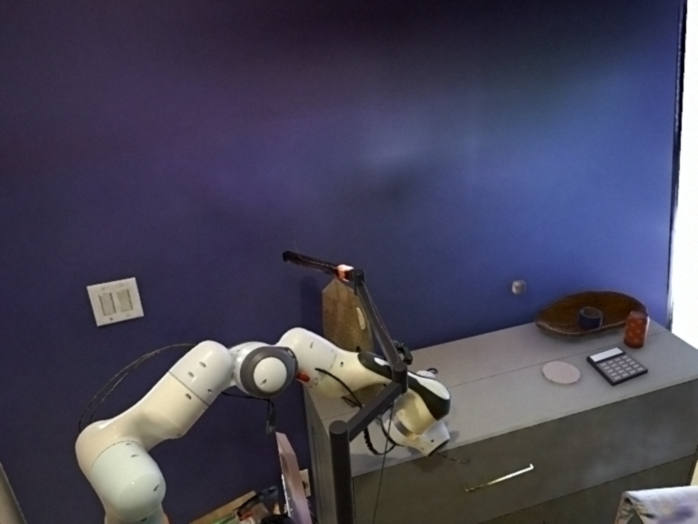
The direct distance between the switch plate near (x=135, y=312) and the can near (x=633, y=324) works out to 1.59 m.
From the viewpoint of this photo, pixel (x=143, y=474) is 1.08 m away.
The distance from the camera to the switch plate near (x=135, y=312) comes out to 1.70 m.
The straight-line distance between the calculator near (x=617, y=367) and the coaster near (x=553, y=370) is 0.20 m.
